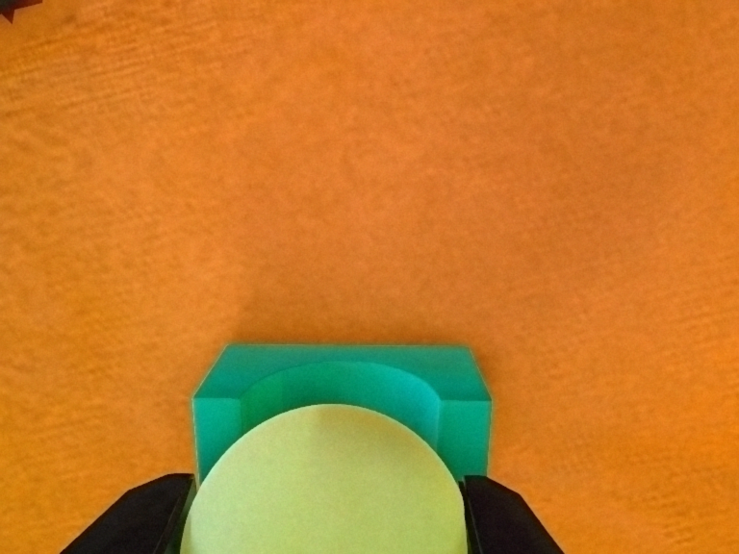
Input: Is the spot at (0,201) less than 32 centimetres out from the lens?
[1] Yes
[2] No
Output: [1]
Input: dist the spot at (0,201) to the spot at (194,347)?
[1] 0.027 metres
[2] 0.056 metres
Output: [2]
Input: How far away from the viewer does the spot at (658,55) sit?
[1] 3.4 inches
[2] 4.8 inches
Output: [2]
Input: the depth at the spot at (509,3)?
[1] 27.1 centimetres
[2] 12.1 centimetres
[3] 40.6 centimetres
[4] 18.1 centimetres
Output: [2]
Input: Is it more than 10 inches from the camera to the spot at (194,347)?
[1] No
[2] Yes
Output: [1]
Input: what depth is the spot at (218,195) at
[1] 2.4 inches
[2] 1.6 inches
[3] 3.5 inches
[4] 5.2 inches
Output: [4]
